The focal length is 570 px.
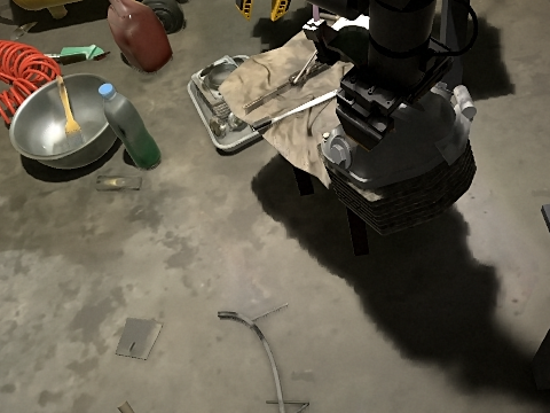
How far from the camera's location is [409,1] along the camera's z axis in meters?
0.46

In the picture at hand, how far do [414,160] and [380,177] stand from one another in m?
0.04

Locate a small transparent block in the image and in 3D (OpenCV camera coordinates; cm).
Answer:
(134, 181), at (-31.8, -5.6, 129.9)

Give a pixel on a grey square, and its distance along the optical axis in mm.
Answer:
(132, 341), 1089 mm

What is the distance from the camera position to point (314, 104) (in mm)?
877

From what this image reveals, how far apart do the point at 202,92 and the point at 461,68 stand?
582 millimetres

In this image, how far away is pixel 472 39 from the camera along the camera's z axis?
0.47 metres

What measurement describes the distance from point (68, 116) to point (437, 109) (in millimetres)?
1025

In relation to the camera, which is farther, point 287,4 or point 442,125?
point 287,4

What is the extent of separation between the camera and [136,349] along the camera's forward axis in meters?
1.08

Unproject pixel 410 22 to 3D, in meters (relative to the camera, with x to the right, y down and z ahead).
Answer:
(0.114, -0.154, 0.470)

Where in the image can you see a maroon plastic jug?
(141, 29)

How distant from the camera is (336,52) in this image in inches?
23.66

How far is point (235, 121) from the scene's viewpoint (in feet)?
4.28

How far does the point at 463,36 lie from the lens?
112.7 cm

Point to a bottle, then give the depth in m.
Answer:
[122, 108], 1.174 m

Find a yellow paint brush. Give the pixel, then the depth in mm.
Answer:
(72, 130), 1393 mm

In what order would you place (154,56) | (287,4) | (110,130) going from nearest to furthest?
1. (287,4)
2. (110,130)
3. (154,56)

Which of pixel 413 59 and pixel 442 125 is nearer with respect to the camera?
pixel 413 59

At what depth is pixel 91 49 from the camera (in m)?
1.57

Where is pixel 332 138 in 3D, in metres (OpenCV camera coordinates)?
(0.070, -0.082, 0.683)

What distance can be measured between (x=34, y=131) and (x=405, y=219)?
3.455ft
